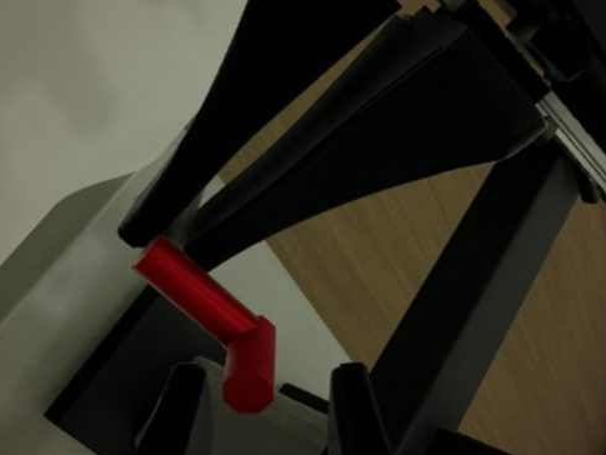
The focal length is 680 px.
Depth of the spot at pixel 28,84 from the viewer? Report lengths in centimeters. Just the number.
29.4

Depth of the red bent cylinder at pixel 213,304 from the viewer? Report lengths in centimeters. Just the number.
12.9

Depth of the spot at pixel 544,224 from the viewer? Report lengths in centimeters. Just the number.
49.9

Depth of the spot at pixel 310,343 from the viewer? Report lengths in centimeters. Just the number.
99.9

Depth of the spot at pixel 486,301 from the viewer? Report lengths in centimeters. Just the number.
45.2

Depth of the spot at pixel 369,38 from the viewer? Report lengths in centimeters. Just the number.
162.0

